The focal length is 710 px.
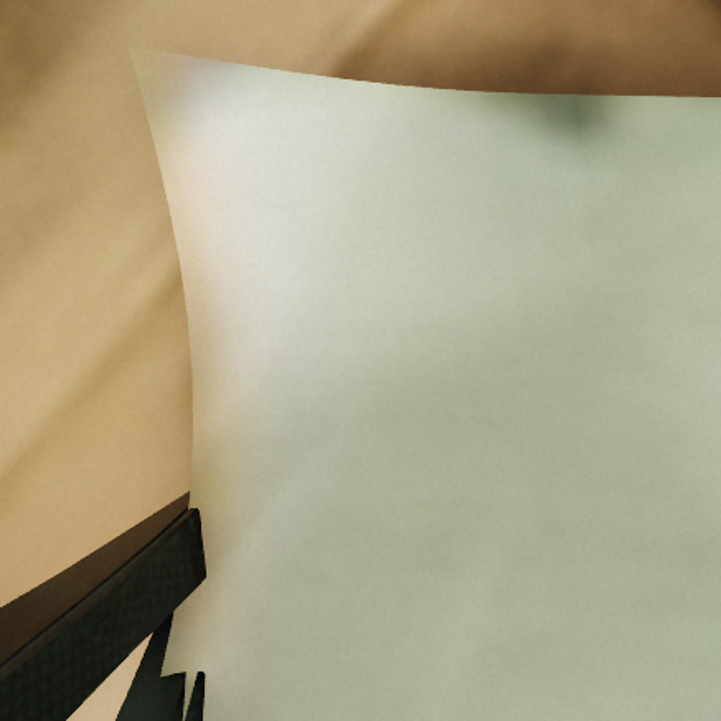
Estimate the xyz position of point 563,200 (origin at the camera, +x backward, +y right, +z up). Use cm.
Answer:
(-9.0, 2.7, 2.0)

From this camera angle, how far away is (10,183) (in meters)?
0.145

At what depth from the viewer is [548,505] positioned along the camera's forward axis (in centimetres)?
8.8

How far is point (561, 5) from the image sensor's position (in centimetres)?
12.6

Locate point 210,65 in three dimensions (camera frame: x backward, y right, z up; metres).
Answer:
(-0.096, -0.016, 0.035)

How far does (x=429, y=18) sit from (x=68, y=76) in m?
0.064

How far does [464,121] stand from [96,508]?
0.312ft

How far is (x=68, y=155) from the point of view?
0.143 metres

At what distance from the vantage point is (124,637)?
0.081m

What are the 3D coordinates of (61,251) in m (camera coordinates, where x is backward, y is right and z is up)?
(-0.143, -0.049, 0.018)

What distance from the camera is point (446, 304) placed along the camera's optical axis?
92 mm

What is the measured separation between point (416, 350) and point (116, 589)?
4.3cm

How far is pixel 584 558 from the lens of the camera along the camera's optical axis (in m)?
0.086

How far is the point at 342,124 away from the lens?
9.3 centimetres

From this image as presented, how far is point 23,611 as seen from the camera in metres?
0.076
